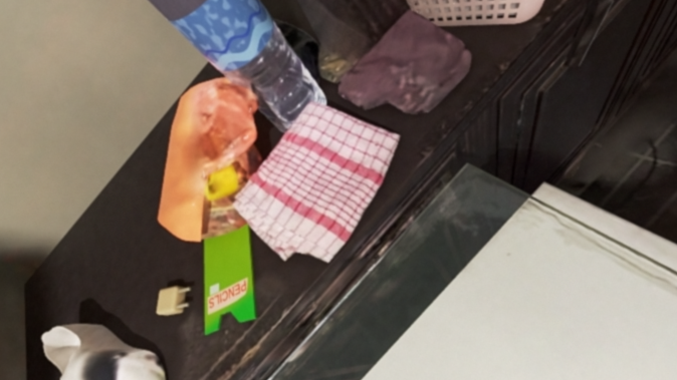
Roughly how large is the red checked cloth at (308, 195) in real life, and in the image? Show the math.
Physical size ≈ 17.1 cm
Edges: (269, 246), (366, 122)
Size in the image = √((366 - 269)² + (246 - 122)²) = 157 px
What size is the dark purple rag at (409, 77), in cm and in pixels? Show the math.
Physical size ≈ 9.2 cm
Edges: (376, 44), (437, 104)
Size in the image = √((437 - 376)² + (104 - 44)²) = 86 px
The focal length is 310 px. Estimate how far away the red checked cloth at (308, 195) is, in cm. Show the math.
Depth = focal length · physical size / size in the image = 310 · 17.1 / 157 = 33.8 cm
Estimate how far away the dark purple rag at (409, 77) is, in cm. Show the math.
Depth = focal length · physical size / size in the image = 310 · 9.2 / 86 = 33.2 cm
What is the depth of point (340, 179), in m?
0.32
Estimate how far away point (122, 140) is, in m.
0.66
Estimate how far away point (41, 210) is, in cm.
65.1
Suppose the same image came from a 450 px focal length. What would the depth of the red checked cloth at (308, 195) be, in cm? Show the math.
Depth = focal length · physical size / size in the image = 450 · 17.1 / 157 = 49.0 cm
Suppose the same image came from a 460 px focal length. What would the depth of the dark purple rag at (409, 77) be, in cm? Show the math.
Depth = focal length · physical size / size in the image = 460 · 9.2 / 86 = 49.2 cm
